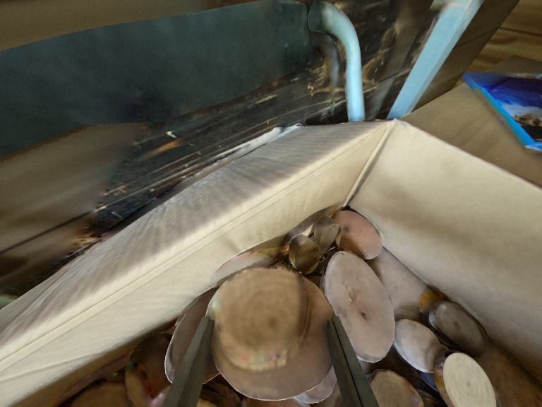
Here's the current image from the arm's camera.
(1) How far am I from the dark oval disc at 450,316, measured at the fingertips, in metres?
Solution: 0.190 m
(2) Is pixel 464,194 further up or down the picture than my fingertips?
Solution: up
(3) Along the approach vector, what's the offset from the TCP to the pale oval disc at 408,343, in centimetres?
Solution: 3.7 cm
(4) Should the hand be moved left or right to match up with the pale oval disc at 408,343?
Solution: right
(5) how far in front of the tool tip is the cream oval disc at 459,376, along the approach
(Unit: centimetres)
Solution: 1.2 cm
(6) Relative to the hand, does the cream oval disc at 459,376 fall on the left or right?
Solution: right
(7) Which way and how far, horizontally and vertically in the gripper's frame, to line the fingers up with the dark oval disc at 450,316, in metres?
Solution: right by 0.175 m / down by 0.054 m
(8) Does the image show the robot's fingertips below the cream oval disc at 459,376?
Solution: no
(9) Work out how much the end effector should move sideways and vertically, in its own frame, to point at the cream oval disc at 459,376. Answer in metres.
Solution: right by 0.152 m / down by 0.073 m
